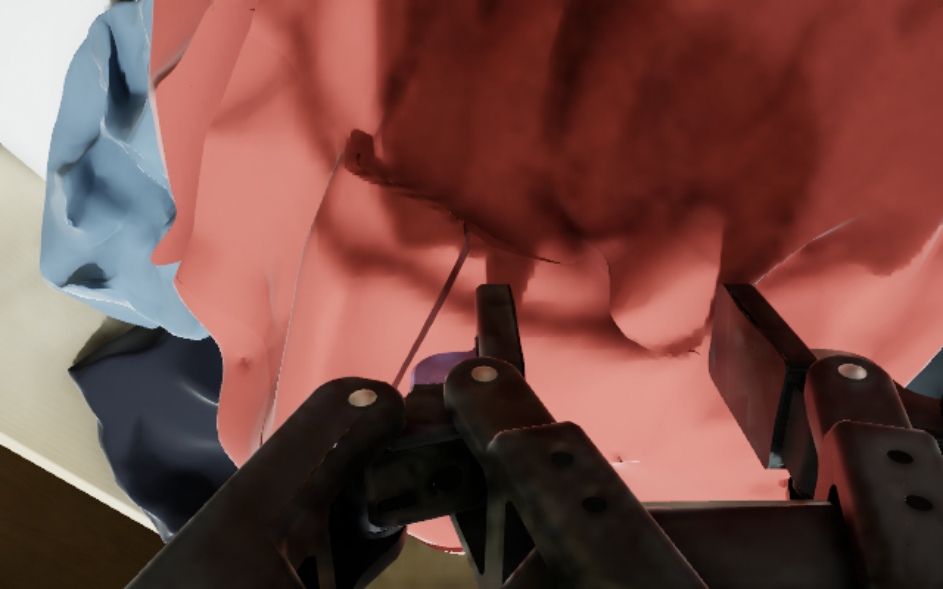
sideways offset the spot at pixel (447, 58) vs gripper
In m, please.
Left: 0.034 m.
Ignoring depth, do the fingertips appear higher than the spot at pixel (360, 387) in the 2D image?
Yes.
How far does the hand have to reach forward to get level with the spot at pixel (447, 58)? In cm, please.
3.7 cm.
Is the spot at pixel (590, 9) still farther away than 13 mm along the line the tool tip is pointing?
Yes.
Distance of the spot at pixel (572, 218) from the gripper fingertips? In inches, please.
1.2 in.
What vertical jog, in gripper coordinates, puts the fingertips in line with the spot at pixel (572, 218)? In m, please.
Up: 0.015 m.
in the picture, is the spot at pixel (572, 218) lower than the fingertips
No.
